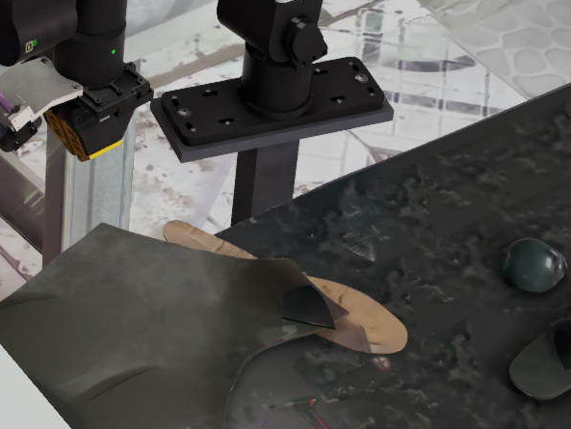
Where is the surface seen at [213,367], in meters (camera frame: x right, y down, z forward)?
(-0.059, 0.124, 1.863)

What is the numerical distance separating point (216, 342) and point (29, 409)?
107.6 cm

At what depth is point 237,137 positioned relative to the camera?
2.06 m

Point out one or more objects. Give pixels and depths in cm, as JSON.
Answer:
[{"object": "dark rounded dome", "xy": [522, 266], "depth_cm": 197.1}]

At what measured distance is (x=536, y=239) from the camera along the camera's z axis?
6.583 feet

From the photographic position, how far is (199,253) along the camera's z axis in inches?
77.31

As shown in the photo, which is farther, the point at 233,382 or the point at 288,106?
the point at 288,106

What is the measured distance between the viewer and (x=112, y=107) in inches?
72.35

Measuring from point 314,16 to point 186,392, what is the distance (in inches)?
14.78

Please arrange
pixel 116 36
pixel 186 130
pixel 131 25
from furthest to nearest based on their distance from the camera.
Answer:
pixel 131 25, pixel 186 130, pixel 116 36

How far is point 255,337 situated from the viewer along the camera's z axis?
1.89 meters

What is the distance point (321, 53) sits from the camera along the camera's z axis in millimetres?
2038

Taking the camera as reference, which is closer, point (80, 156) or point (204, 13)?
point (80, 156)

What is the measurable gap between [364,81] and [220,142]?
6.24 inches

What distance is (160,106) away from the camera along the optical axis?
2088 mm

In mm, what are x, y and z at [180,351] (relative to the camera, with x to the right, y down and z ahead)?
(-86, 112, 1875)

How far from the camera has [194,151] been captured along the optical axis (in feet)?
6.71

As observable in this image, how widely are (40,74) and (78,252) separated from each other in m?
0.18
